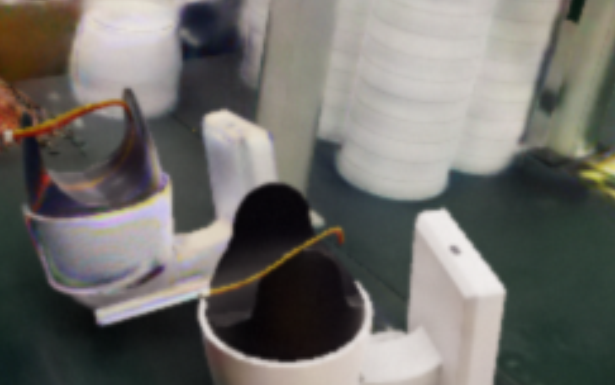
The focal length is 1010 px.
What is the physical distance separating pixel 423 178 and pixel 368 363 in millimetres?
358

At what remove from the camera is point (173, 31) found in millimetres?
1082

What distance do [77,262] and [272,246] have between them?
0.148 m

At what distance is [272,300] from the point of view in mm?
591

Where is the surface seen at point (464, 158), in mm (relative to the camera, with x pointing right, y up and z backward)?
(168, 37, -1097)

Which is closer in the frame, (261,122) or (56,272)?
(56,272)

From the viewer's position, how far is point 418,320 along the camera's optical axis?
2.373 feet

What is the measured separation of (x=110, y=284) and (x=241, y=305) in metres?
0.123

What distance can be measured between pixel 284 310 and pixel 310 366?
41 millimetres

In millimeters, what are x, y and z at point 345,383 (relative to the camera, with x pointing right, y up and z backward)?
(24, -120, -638)

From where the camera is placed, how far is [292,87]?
0.840 meters

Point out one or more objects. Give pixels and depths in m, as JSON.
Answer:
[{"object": "white round housing", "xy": [125, 188], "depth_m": 0.722}]

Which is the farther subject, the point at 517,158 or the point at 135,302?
the point at 517,158

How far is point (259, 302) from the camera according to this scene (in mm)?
594

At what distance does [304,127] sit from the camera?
0.874 metres

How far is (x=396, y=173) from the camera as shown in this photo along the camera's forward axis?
101.0 cm

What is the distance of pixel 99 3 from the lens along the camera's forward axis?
110.6 cm

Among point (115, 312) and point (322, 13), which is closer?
point (115, 312)
